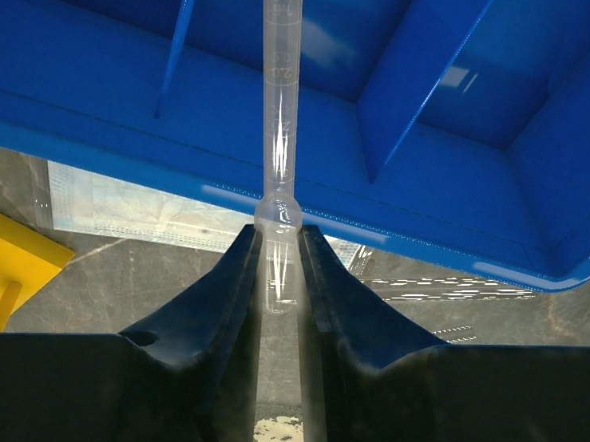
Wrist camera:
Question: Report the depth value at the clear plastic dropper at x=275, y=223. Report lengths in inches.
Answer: 5.2 in

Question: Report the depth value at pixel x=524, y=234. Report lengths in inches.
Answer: 8.9 in

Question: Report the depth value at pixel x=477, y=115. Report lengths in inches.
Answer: 10.2 in

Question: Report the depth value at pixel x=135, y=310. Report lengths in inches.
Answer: 15.0 in

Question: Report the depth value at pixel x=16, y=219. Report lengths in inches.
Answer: 12.5 in

